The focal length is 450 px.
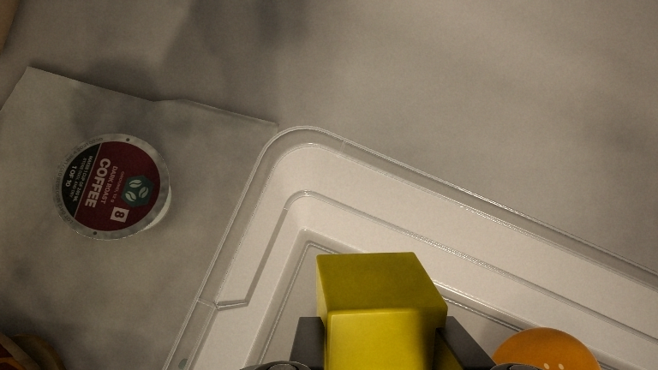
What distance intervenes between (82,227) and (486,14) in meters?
0.277

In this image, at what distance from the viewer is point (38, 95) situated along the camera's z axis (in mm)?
251

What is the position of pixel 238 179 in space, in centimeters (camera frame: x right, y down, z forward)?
(-5.2, -0.3, 26.0)

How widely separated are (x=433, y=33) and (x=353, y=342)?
0.799 feet

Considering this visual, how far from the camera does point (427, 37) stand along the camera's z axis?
0.975 feet

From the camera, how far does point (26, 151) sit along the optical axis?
0.245 metres

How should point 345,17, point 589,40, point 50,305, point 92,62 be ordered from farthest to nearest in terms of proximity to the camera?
point 589,40, point 345,17, point 92,62, point 50,305

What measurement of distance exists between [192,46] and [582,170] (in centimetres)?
26.2

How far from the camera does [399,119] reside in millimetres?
285

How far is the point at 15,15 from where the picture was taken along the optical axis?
26.0 cm

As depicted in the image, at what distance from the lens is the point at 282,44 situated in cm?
28.1

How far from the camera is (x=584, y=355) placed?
0.256 m

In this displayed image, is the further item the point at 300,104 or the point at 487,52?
the point at 487,52

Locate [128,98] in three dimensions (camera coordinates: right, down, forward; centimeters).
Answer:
(-11.4, -5.0, 25.7)

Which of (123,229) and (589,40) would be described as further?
(589,40)

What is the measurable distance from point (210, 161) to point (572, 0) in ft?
0.900

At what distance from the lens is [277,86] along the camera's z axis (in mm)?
276

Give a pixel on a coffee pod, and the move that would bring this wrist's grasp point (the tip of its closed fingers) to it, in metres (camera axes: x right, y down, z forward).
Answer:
(117, 184), offset (-0.110, -0.045, 0.086)
